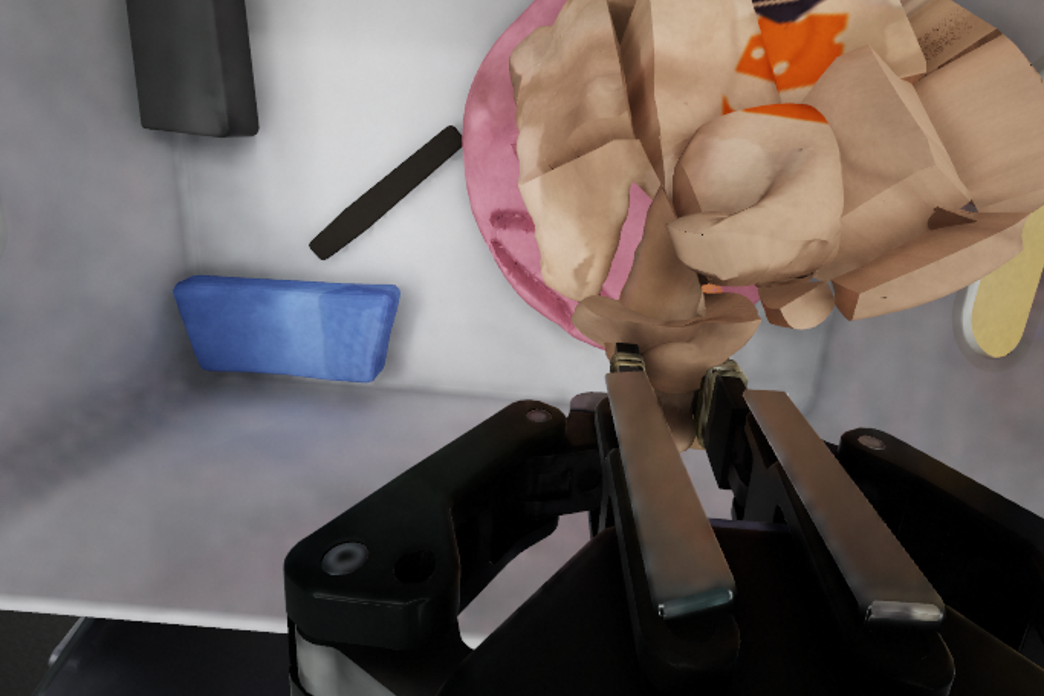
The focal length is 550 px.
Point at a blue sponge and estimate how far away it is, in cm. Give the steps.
Location: (304, 323)
Edges: (183, 323), (389, 334)
Span in the image = sqrt((389 - 183)**2 + (334 - 323)**2) = 206 px
Physical span ~ 10.8 cm
Distance = focal length * physical span / span in the image = 550 * 10.8 / 206 = 28.8 cm
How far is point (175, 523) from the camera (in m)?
0.209
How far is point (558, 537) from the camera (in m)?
0.218
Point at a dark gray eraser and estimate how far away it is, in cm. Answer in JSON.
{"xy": [185, 37], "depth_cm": 25.0}
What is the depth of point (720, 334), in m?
0.150
